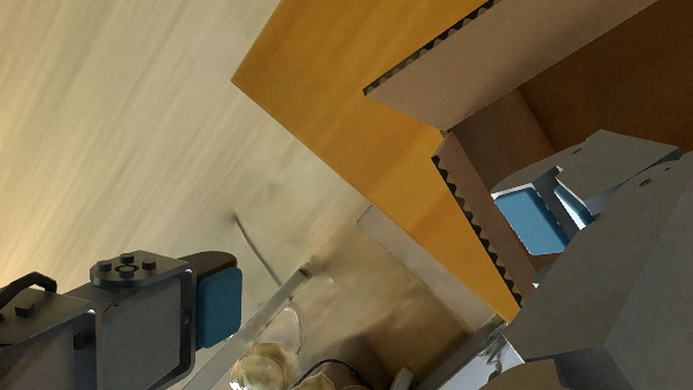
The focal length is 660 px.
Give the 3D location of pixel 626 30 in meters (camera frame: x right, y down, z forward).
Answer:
(0.192, -0.113, 0.450)

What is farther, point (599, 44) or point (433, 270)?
point (433, 270)

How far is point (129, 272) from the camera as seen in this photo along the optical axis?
170mm

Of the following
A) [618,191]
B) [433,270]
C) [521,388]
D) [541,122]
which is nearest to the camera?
[521,388]

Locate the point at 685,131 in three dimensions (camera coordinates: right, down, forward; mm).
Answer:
(237, -44, 458)

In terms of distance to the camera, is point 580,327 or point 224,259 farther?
point 224,259

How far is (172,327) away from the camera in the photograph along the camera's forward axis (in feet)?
0.602

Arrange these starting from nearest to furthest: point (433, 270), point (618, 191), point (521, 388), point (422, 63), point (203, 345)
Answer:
1. point (521, 388)
2. point (618, 191)
3. point (203, 345)
4. point (422, 63)
5. point (433, 270)

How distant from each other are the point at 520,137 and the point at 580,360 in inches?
13.49

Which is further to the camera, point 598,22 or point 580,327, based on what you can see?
point 598,22

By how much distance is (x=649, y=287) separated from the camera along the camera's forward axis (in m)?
0.096

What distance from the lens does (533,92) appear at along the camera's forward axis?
1.588ft

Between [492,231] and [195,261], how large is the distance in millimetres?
119

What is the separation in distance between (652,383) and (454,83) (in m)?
0.184

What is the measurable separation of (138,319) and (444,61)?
5.56 inches

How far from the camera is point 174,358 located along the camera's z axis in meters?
0.186

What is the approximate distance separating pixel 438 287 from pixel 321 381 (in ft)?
1.012

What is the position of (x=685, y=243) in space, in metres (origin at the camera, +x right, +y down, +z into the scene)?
(0.055, 0.008, 0.107)

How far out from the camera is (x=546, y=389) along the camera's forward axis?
8.5 cm

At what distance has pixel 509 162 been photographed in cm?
36.5

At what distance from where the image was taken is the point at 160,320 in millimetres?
177

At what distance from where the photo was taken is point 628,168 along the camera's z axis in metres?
0.142

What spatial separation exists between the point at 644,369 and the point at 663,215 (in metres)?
0.031
